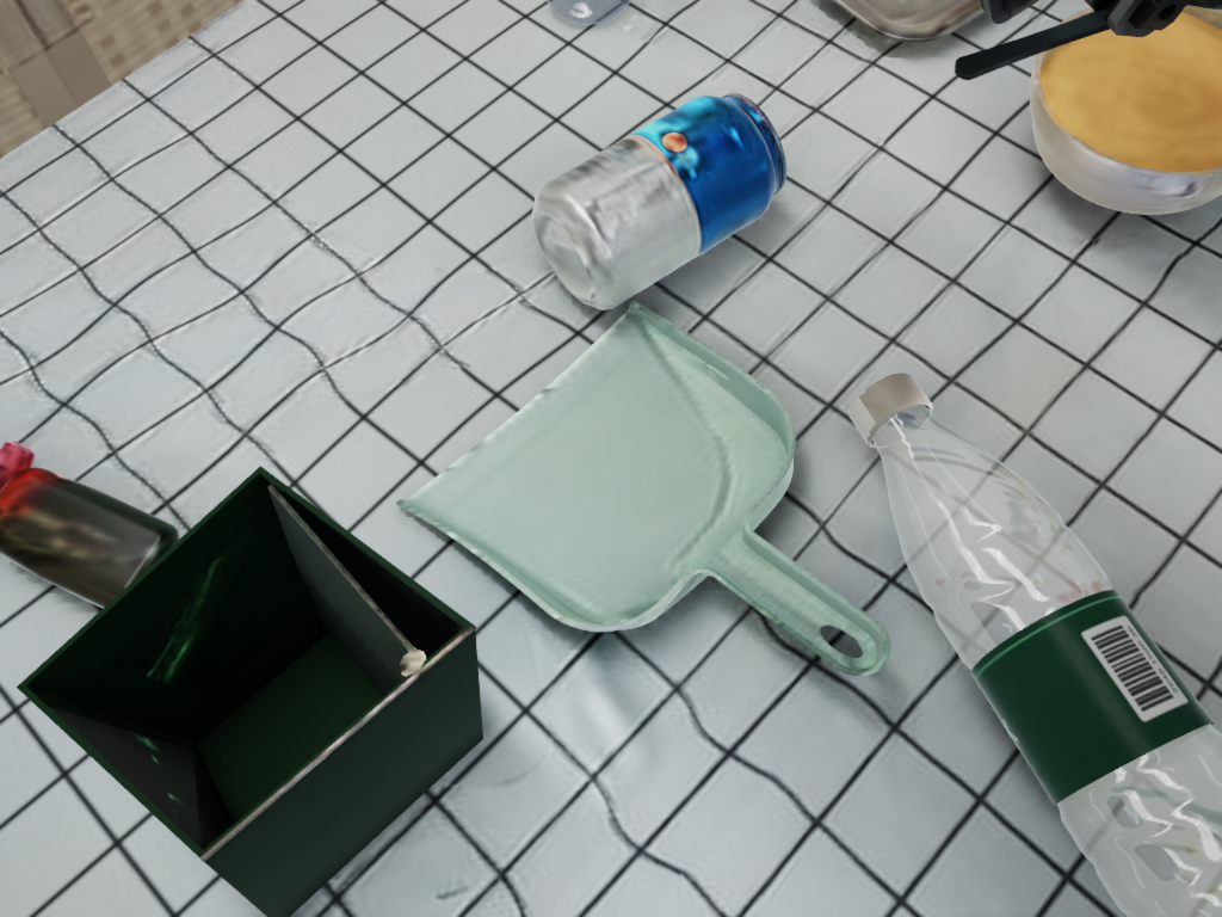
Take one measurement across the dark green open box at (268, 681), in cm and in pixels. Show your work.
True size ≈ 13.0 cm
Endpoints: (157, 560), (395, 819)
Size in the image = √((395 − 157)² + (819 − 560)²) = 352 px
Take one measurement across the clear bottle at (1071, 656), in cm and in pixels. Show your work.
True size ≈ 5.9 cm
Endpoints: (992, 707), (1135, 616)
Size in the image = √((1135 − 992)² + (707 − 616)²) = 169 px
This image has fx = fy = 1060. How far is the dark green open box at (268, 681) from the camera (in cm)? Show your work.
Depth = focal length × true size / size in the image = 1060 × 13.0 / 352 = 39.1 cm
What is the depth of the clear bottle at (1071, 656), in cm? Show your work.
Depth = focal length × true size / size in the image = 1060 × 5.9 / 169 = 37.0 cm
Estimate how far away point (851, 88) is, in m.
0.584
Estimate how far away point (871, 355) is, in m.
0.498
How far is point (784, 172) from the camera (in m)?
0.511
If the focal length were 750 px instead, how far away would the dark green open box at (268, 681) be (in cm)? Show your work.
Depth = focal length × true size / size in the image = 750 × 13.0 / 352 = 27.7 cm
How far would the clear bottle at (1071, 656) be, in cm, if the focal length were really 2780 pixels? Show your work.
Depth = focal length × true size / size in the image = 2780 × 5.9 / 169 = 97.1 cm
